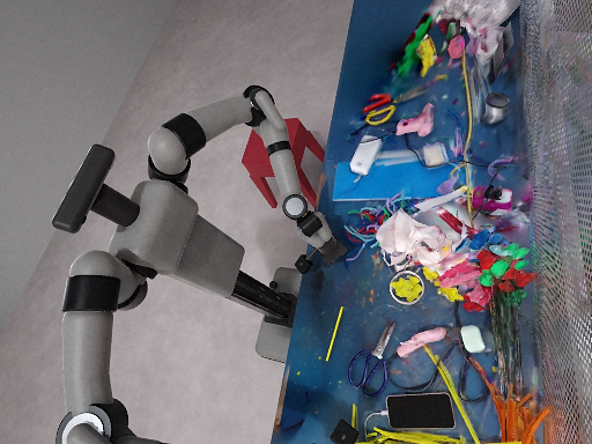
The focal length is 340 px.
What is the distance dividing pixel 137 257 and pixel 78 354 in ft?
0.677

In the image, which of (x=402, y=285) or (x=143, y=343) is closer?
(x=402, y=285)

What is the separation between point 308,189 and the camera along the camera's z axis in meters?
1.995

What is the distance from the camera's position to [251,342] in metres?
1.968

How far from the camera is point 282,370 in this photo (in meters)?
1.833

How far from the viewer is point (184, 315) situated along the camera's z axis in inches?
87.69

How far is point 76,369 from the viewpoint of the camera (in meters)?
0.563

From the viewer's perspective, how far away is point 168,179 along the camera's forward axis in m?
0.808

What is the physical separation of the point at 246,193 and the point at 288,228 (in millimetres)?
471

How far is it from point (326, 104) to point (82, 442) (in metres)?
2.412

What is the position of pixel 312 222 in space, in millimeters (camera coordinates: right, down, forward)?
(43, 2, 888)

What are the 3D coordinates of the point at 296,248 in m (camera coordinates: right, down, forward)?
(0.004, 0.160, 2.118)

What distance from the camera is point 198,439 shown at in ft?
6.065

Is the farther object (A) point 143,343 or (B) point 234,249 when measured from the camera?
(A) point 143,343

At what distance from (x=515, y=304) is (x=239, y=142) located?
230.2 centimetres

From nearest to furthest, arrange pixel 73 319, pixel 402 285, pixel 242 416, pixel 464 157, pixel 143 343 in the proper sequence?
pixel 73 319 < pixel 402 285 < pixel 464 157 < pixel 242 416 < pixel 143 343

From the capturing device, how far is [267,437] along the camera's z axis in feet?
5.643
